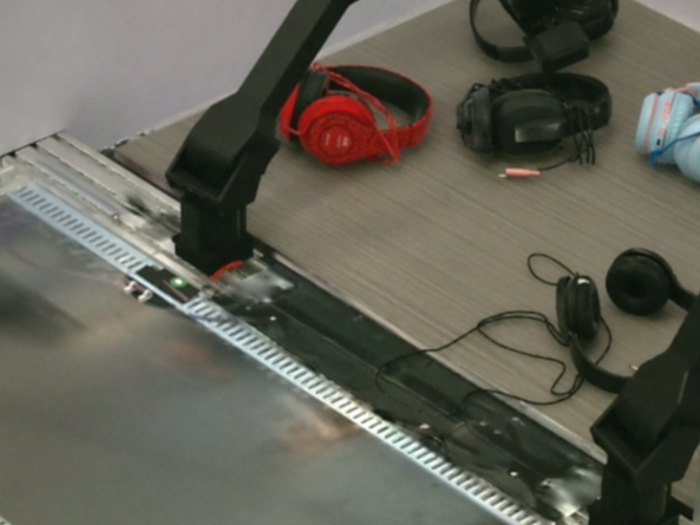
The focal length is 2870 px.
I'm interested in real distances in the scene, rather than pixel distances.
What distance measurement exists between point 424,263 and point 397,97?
0.320 meters

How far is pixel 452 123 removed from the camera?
10.859ft

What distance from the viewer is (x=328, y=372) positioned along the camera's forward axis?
113.70 inches

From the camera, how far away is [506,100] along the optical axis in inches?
126.54

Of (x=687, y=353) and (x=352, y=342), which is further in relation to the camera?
(x=352, y=342)

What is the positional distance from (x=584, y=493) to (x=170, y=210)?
65.6 cm

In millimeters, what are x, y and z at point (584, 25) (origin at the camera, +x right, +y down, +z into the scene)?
(279, -282, 3408)

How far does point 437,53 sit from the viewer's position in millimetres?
3446

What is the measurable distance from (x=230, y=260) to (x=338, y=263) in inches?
4.56

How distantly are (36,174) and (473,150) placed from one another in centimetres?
49.0

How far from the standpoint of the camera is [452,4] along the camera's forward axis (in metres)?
3.552

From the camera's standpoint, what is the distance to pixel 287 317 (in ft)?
9.732

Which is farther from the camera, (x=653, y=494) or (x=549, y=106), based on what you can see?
(x=549, y=106)

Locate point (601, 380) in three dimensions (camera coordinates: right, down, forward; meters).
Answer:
(0.251, 0.118, 2.861)

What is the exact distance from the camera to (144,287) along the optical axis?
118.81 inches

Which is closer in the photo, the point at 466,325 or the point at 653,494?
the point at 653,494

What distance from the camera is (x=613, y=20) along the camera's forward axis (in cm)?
343.2
